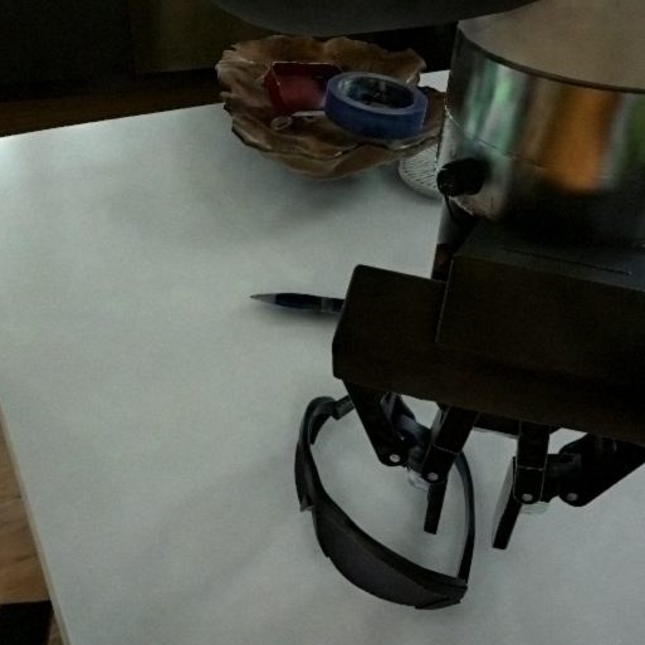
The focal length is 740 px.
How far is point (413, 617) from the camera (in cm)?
35.1
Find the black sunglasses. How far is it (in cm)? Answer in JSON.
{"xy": [371, 560], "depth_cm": 33.5}
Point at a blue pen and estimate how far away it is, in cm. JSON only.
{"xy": [302, 301], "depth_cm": 52.0}
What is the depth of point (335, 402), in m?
0.419
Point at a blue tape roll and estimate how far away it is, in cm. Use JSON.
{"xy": [375, 127], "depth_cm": 66.6}
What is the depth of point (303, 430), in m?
0.381
